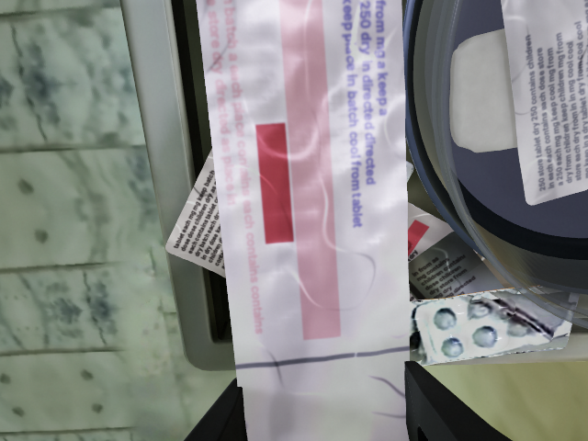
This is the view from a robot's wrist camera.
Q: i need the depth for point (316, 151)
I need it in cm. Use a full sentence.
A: The depth of point (316, 151) is 9.2 cm.
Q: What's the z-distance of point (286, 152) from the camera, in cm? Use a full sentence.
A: The distance between the lens and point (286, 152) is 9.1 cm.
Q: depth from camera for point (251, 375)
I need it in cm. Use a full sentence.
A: The z-distance from the camera to point (251, 375) is 10.1 cm.
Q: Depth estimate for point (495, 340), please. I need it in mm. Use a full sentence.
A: Point (495, 340) appears at a camera distance of 204 mm.
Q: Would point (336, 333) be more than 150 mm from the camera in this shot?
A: No
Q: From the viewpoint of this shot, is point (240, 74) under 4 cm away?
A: No
